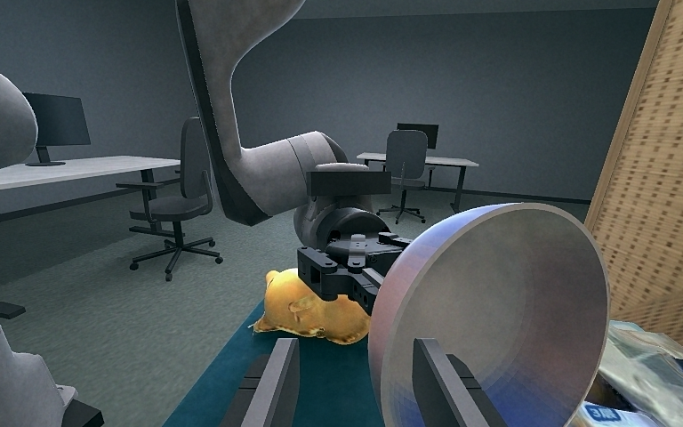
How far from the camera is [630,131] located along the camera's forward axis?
804mm

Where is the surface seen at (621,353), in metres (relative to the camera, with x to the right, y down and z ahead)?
(0.371, 0.186, 0.354)

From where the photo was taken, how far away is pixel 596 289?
0.130 meters

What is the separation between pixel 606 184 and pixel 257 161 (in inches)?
43.25

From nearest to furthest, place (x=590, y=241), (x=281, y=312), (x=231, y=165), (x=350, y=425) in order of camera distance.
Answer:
(x=590, y=241)
(x=231, y=165)
(x=350, y=425)
(x=281, y=312)

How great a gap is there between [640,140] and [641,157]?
0.053m

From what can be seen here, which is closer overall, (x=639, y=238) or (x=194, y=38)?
(x=194, y=38)

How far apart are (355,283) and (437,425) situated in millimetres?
98

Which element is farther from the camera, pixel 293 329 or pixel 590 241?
pixel 293 329

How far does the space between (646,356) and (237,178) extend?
564mm

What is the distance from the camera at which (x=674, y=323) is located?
67.5 centimetres

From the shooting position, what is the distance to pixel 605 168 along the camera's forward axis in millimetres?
858

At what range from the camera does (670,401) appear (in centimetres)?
29.3

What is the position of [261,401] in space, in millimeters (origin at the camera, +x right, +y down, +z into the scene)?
(-20, 47, 67)

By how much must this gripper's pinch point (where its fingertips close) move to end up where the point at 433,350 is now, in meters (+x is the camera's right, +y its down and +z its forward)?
(0.024, -0.010, -0.006)

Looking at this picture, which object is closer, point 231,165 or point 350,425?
point 231,165

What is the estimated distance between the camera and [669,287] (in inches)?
27.23

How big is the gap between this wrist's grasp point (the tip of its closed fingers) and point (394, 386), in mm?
51

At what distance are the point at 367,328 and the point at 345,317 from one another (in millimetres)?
48

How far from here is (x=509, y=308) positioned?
15.7cm

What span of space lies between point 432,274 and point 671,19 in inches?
45.45

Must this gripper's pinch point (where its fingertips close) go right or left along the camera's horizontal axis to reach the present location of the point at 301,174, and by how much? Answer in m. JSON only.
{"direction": "left", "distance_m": 0.057}

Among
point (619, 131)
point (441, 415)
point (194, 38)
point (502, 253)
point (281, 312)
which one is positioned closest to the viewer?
point (441, 415)

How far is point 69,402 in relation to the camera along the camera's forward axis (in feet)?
1.061

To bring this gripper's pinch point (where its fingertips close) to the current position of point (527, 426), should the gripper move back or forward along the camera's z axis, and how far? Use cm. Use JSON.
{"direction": "forward", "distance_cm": 4.1}

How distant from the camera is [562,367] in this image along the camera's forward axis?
0.460 feet

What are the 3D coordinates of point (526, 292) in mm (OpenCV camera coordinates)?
(106, 45, 153)
